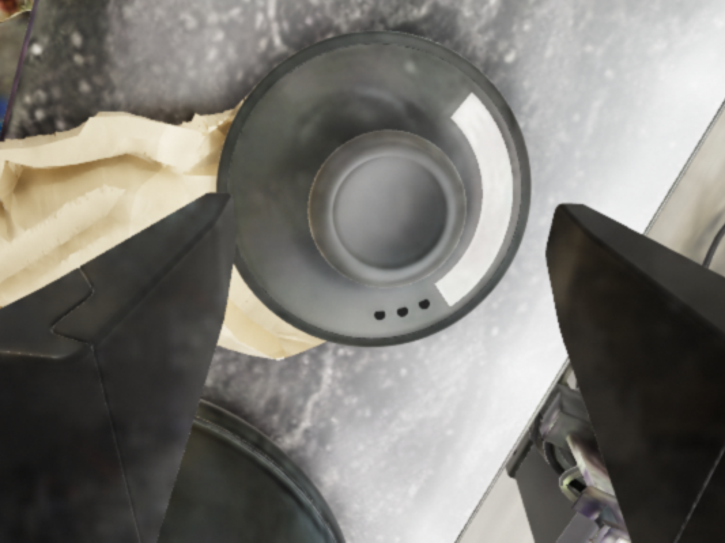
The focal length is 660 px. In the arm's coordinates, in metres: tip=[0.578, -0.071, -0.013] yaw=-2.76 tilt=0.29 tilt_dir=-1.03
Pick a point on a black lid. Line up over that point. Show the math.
Black lid: pixel (408, 196)
Where the gripper would land: (389, 194)
Gap right in the image ≈ 0.004 m
Gap up in the image ≈ -0.001 m
Image right, in the arm's axes = (cos(yaw), sin(yaw)) = (cos(-2.76), sin(-2.76)) = (-0.928, -0.372)
Image up, in the arm's axes = (-sin(yaw), cos(yaw)) = (0.372, -0.928)
Move = gap right × image right + gap up × image up = 0.004 × (-0.928, -0.372) + (-0.001) × (0.372, -0.928) = (-0.004, -0.001) m
Target = tip + move = (0.578, -0.071) + (-0.004, -0.001) = (0.574, -0.072) m
Length of the move = √((-0.004)² + (-0.001)²) = 0.004 m
Lined up before the move (within 0.02 m)? 0.004 < 0.02, so yes
